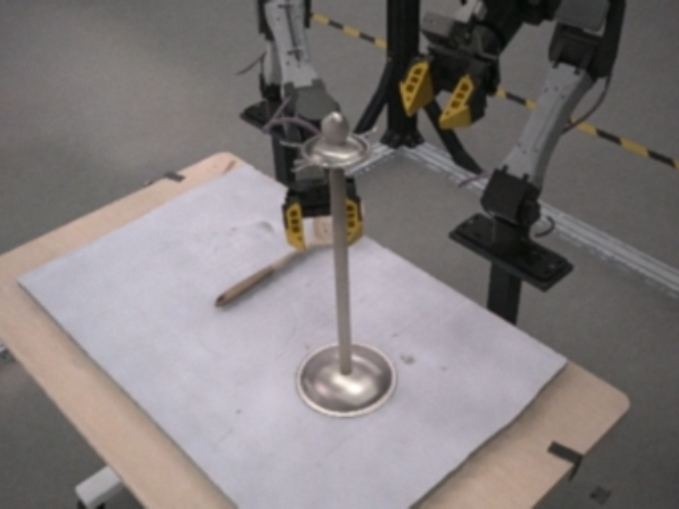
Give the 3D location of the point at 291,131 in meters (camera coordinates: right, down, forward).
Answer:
(-0.073, -0.189, 1.227)

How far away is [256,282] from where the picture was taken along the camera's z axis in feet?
4.379

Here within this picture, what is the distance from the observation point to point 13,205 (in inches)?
106.63

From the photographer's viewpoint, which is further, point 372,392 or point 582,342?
point 582,342

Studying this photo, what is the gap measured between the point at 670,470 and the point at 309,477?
109.6 centimetres

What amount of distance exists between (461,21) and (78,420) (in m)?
0.767

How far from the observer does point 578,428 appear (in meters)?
1.107

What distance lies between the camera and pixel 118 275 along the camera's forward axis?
4.531 ft

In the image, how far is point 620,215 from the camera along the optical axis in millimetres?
2535

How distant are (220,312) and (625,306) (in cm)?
134.6

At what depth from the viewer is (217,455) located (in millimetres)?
1077

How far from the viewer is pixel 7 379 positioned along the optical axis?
2088 millimetres

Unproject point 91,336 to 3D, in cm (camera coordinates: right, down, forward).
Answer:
(-39.0, 12.9, 126.7)

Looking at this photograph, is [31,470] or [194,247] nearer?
[194,247]

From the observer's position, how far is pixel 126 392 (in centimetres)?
117.8

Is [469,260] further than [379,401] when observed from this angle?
Yes

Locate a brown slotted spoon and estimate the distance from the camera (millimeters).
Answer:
(318, 236), 1436 millimeters

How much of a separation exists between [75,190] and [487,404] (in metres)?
2.036

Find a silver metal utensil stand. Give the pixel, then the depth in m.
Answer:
(371, 376), 1.159 m
